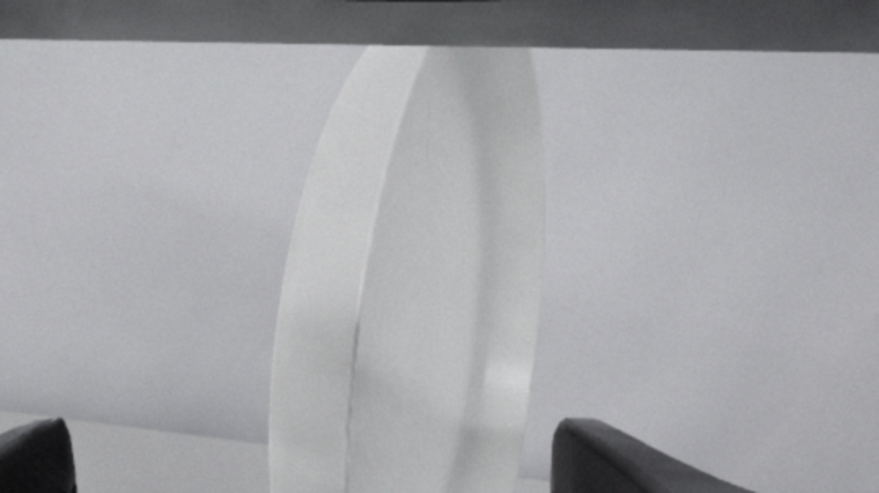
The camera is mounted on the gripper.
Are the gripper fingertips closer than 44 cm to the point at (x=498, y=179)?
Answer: Yes.
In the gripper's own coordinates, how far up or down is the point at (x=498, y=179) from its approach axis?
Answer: 1.8 cm up.
